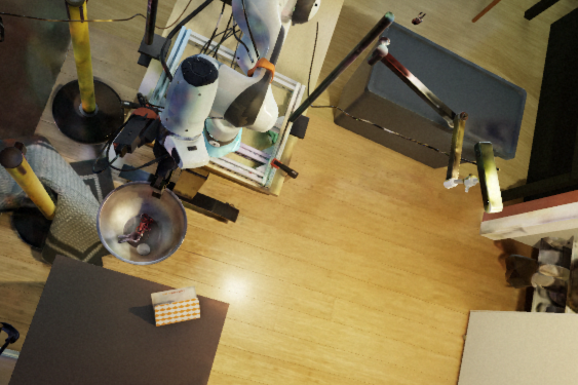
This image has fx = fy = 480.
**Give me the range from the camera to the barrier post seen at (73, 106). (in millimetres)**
2396 mm.

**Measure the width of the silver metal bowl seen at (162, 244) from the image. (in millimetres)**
196 mm.

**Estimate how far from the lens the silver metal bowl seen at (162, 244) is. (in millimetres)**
1132 mm.

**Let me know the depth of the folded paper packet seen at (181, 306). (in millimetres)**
986 mm.

